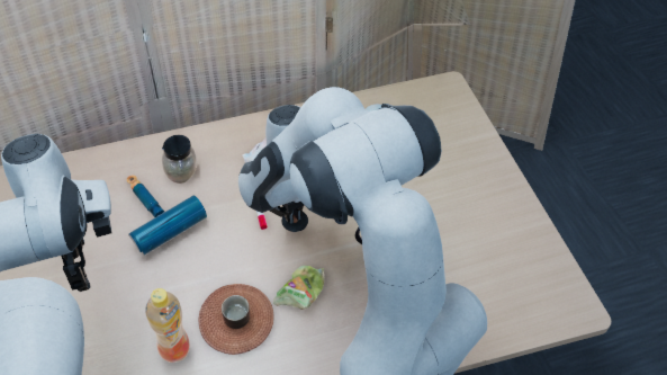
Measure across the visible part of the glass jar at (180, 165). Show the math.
Actual size ≈ 8.4 cm
Edge pixels: (163, 170), (196, 162)
Size in pixels = √((196 − 163)² + (170 − 162)²) = 34 px
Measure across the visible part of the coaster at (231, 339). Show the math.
Actual size ≈ 15.9 cm
Edge pixels: (209, 345), (262, 292)
Size in pixels = √((262 − 209)² + (345 − 292)²) = 75 px
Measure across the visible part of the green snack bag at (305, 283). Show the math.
Actual size ≈ 11.0 cm
Edge pixels: (287, 306), (318, 269)
Size in pixels = √((318 − 287)² + (306 − 269)²) = 48 px
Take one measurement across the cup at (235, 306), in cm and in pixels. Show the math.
Actual size ≈ 6.8 cm
Edge pixels: (235, 295), (235, 328)
Size in pixels = 328 − 295 = 33 px
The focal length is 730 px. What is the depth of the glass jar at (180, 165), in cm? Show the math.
Distance from the camera = focal length × actual size / size in pixels = 730 × 8.4 / 34 = 180.4 cm
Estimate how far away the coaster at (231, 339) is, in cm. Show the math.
Distance from the camera = focal length × actual size / size in pixels = 730 × 15.9 / 75 = 154.8 cm
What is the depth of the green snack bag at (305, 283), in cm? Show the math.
Distance from the camera = focal length × actual size / size in pixels = 730 × 11.0 / 48 = 167.3 cm
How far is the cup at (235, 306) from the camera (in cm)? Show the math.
Distance from the camera = focal length × actual size / size in pixels = 730 × 6.8 / 33 = 150.4 cm
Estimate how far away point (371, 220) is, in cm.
96.8
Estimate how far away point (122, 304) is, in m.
1.592
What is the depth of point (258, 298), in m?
1.577
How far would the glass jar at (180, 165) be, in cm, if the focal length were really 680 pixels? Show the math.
Distance from the camera = focal length × actual size / size in pixels = 680 × 8.4 / 34 = 168.0 cm
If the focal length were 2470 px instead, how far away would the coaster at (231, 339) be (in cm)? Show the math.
Distance from the camera = focal length × actual size / size in pixels = 2470 × 15.9 / 75 = 523.6 cm
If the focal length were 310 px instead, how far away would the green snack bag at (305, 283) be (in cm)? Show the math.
Distance from the camera = focal length × actual size / size in pixels = 310 × 11.0 / 48 = 71.0 cm
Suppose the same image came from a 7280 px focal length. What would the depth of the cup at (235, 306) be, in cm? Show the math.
Distance from the camera = focal length × actual size / size in pixels = 7280 × 6.8 / 33 = 1500.1 cm
